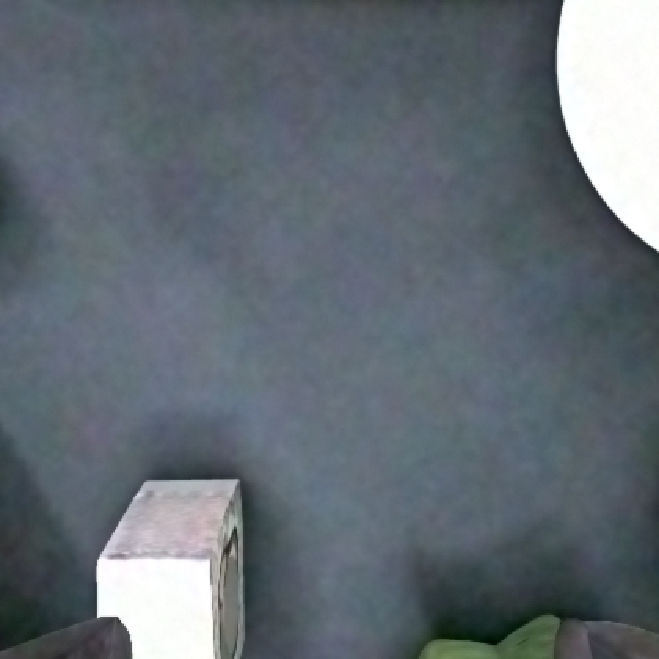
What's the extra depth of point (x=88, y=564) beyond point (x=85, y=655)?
10.0cm
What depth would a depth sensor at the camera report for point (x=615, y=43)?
15.2cm
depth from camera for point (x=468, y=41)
16.1cm
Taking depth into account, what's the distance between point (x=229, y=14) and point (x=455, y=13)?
5.1cm
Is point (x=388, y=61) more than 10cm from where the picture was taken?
yes
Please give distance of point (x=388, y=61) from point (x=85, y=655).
12.4cm
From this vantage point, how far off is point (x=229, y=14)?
16.1cm
